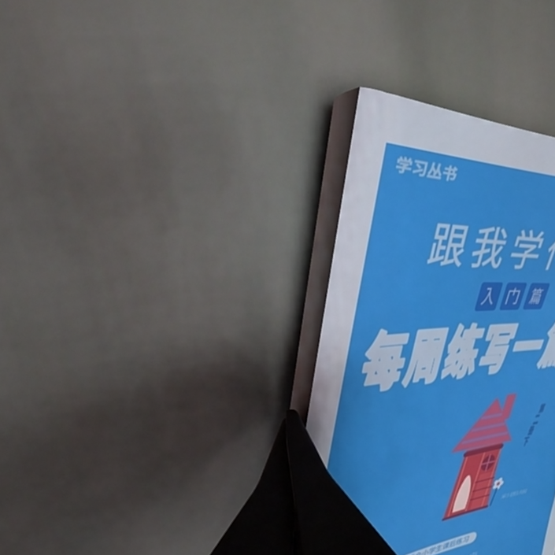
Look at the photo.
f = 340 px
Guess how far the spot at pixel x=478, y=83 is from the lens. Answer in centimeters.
11.4 centimeters
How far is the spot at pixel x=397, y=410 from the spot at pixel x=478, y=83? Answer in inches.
4.5 inches
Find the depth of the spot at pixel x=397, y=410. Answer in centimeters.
11.7 centimeters
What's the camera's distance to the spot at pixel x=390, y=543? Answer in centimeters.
13.8 centimeters
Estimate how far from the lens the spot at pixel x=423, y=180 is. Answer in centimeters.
9.3 centimeters
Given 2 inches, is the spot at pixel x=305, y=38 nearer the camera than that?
No
